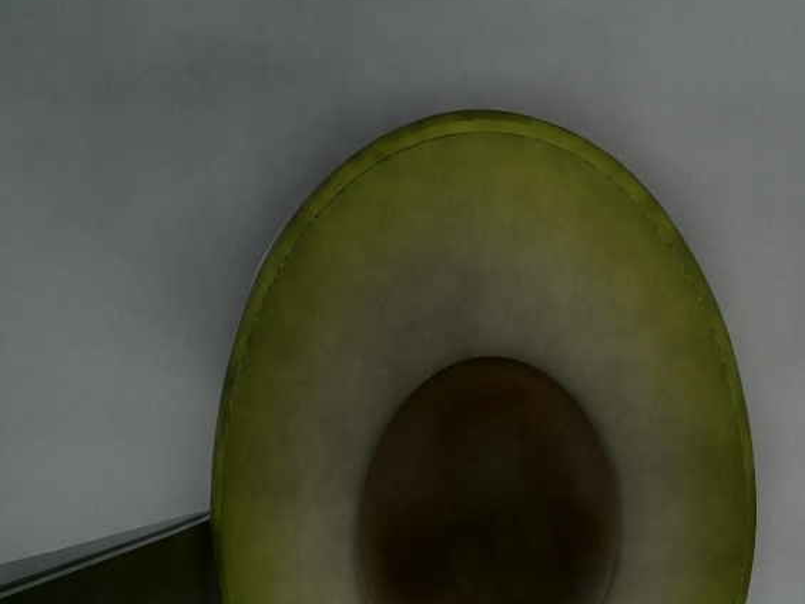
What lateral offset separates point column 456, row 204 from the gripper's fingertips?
left: 0.8 centimeters

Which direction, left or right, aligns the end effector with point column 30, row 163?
left

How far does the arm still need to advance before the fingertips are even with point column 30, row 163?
4.2 centimeters

